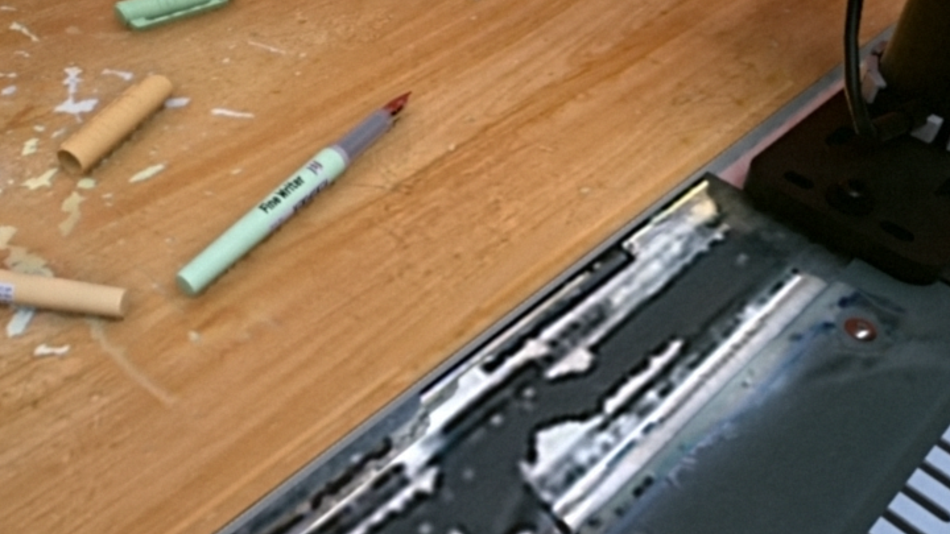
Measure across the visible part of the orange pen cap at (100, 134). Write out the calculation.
True size ~ 5.7 cm
Edge pixels: (63, 166), (167, 79)
Apparent size = sqrt((167 - 63)**2 + (166 - 79)**2) = 136 px
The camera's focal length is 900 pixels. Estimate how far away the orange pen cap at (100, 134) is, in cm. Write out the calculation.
Depth = focal length * true size / apparent size = 900 * 5.7 / 136 = 37.7 cm
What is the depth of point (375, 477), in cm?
25.1
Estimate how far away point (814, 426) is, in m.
0.257
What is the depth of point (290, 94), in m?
0.385
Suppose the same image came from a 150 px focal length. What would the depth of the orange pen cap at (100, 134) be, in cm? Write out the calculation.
Depth = focal length * true size / apparent size = 150 * 5.7 / 136 = 6.3 cm
